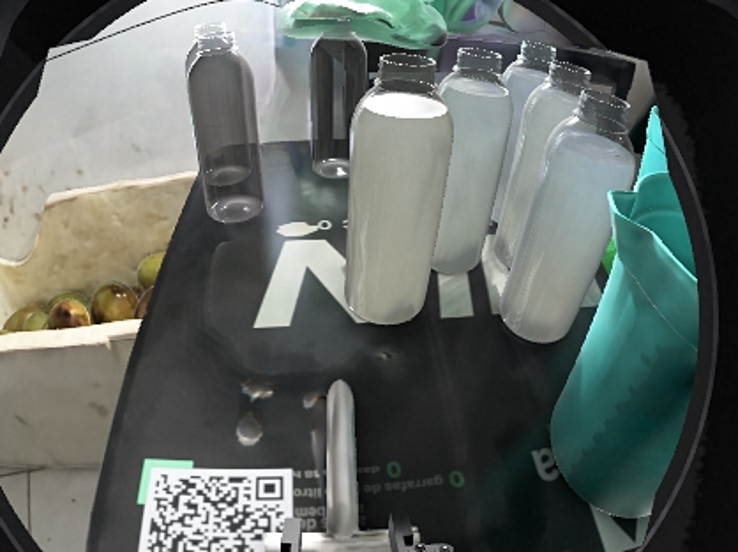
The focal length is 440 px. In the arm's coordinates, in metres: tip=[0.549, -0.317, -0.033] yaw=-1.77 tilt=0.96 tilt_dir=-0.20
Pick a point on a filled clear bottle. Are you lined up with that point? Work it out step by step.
Filled clear bottle: at (385, 200)
Spot straight below the gripper: (343, 550)
Error right in the image ≈ 0.031 m
Error up in the image ≈ 0.182 m
Image right, in the arm's axes = (cos(yaw), sin(yaw)) = (cos(-1.77), sin(-1.77)) = (-0.198, -0.980)
Image up, in the arm's axes = (-sin(yaw), cos(yaw)) = (0.980, -0.198)
Move = error right × image right + error up × image up = 0.031 × (-0.198, -0.980) + 0.182 × (0.980, -0.198) = (0.172, -0.066) m
Goal = tip + move = (0.549, -0.317) + (0.172, -0.066) = (0.721, -0.383) m
Length of the move = √(0.172² + (-0.066)²) = 0.184 m
Lined up (within 0.02 m)? 0.184 ≥ 0.02, so no
